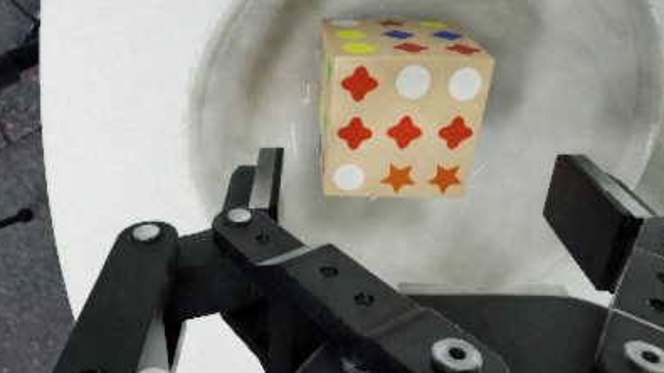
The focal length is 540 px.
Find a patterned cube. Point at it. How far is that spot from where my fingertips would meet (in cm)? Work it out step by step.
Where the fingertips would meet: pixel (409, 166), depth ≈ 17.0 cm
Patterned cube: pixel (412, 111), depth ≈ 18.4 cm
Forward = object depth − fingertip depth = 18.4 − 17.0 = 1.4 cm
Right of the fingertips ≈ 0.4 cm
Down from the fingertips ≈ -2.0 cm
Distance = √(forward² + right² + down²) = √(1.4² + 0.4² + (-2.0)²) = 2.5 cm
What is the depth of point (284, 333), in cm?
9.7
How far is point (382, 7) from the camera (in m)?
0.22
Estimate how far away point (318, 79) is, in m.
0.24
